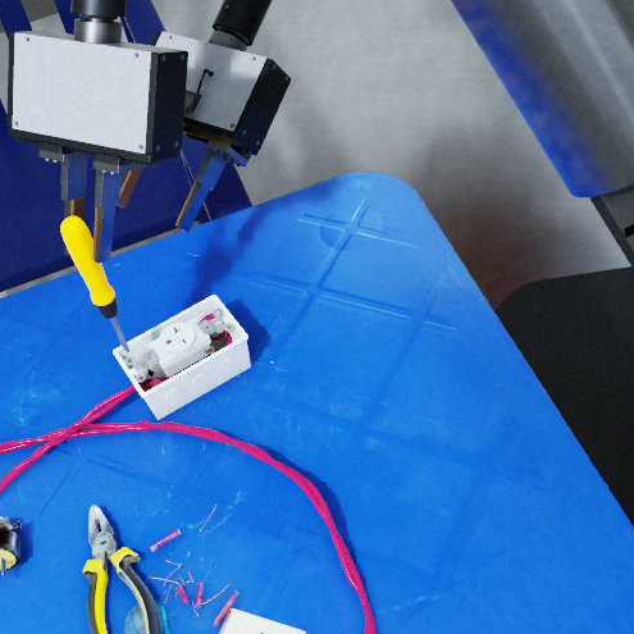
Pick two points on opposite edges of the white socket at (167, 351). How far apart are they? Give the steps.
True size ≈ 9.4 cm
Opposite edges: (135, 369), (225, 321)
Apparent size = √((225 − 135)² + (369 − 321)²) = 102 px
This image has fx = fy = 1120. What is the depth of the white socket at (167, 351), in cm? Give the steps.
Distance = focal length × true size ÷ apparent size = 1120 × 9.4 ÷ 102 = 103.2 cm
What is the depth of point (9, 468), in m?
1.039
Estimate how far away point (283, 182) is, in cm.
236.1
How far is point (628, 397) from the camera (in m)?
1.457
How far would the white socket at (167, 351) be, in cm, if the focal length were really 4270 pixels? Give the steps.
Distance = focal length × true size ÷ apparent size = 4270 × 9.4 ÷ 102 = 393.5 cm
